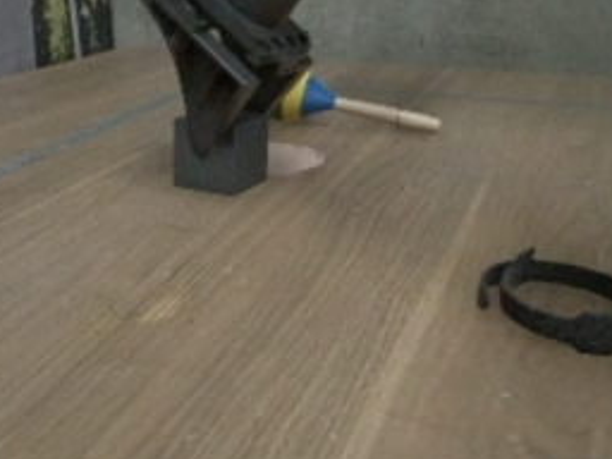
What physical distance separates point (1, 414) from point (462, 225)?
0.341 meters

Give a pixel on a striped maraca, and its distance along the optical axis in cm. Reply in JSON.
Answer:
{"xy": [311, 94], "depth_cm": 82.8}

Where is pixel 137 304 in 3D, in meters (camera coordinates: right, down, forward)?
(-0.088, 0.039, 0.435)

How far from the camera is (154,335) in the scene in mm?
403

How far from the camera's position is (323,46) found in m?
1.266

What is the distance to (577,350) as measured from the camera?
0.411 meters

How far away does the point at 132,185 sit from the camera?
634 mm

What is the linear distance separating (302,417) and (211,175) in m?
0.302

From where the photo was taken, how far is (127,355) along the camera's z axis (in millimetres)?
384

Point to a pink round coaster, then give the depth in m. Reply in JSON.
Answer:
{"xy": [295, 158], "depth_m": 0.707}

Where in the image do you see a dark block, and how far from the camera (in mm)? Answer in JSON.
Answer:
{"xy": [240, 139], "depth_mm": 607}

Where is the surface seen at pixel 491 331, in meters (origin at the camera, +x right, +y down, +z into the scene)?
(0.089, 0.050, 0.428)

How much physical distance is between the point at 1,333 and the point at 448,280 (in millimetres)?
243

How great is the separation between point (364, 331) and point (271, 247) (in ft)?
0.394

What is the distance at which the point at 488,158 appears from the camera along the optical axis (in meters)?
0.745

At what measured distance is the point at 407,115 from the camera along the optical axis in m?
0.821

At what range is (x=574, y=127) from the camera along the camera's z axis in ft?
2.856
